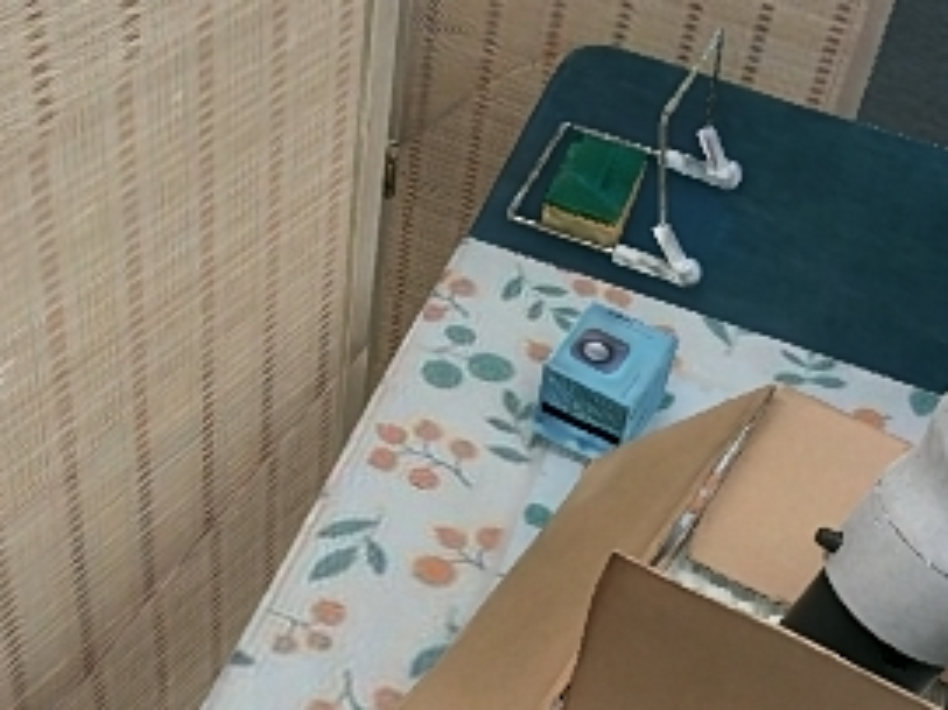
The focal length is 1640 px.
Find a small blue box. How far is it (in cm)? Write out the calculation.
Location: (592, 417)
Endpoints: (573, 451), (630, 318)
Size in the image = √((630 − 573)² + (451 − 318)²) = 145 px
Physical size ≈ 10.6 cm
Depth = focal length × physical size ÷ size in the image = 1640 × 10.6 ÷ 145 = 119.9 cm
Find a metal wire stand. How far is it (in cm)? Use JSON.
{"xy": [711, 145], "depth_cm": 140.5}
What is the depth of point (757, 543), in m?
0.94
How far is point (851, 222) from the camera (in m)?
1.43
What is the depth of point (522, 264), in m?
1.34
